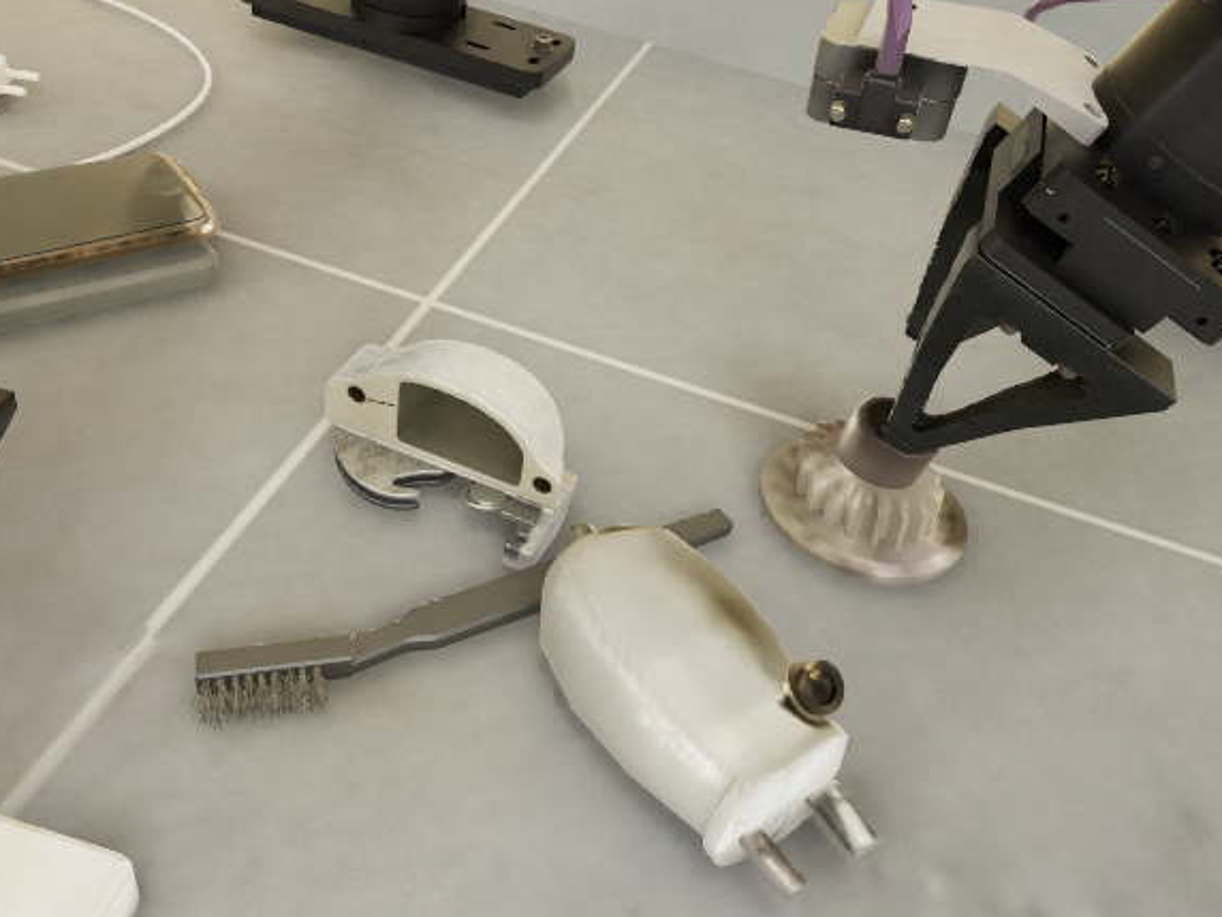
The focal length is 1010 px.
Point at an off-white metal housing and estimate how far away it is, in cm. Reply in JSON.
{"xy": [475, 428], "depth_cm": 36.9}
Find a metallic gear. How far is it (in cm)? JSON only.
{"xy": [855, 499], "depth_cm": 36.4}
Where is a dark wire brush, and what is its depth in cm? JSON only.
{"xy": [421, 627], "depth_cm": 31.4}
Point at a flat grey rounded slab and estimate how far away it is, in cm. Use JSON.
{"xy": [56, 296], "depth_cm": 40.1}
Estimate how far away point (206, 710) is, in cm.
29.0
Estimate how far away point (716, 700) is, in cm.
26.4
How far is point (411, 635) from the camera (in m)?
0.311
